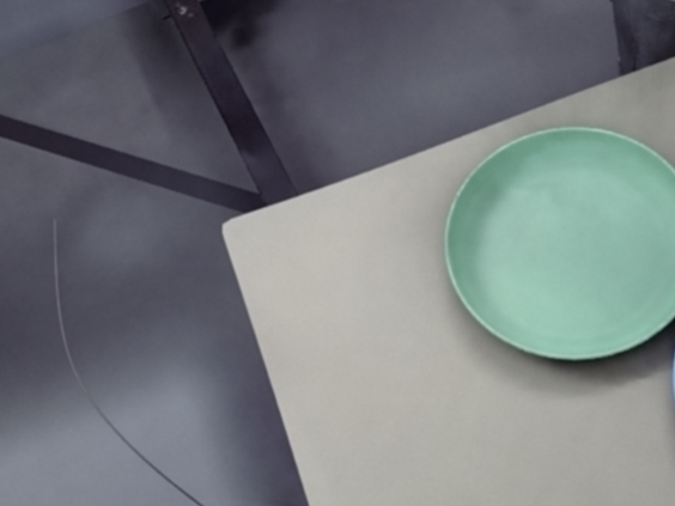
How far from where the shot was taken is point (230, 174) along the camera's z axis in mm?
1938

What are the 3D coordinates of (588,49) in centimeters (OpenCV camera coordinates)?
(39.1, -31.7, 192.6)

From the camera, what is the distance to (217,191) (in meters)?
1.928

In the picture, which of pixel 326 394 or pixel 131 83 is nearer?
pixel 326 394

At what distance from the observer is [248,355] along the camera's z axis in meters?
1.803

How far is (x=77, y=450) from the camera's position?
70.29 inches

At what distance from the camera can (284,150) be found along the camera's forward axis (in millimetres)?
1940

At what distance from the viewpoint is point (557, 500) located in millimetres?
865

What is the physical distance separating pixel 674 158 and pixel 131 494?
1.042 meters

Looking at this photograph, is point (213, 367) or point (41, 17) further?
point (41, 17)

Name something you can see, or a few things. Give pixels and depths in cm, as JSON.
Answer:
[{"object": "green plate", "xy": [517, 229], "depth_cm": 95.3}]

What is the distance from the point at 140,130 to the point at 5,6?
375mm

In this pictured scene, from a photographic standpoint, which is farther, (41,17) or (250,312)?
(41,17)

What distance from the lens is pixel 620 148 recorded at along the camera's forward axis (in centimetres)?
95.3

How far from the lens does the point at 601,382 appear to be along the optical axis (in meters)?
0.896

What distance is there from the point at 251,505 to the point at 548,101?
755 millimetres

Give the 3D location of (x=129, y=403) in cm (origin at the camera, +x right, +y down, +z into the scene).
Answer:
(-30.0, 21.8, 180.2)

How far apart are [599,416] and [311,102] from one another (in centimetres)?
116.3
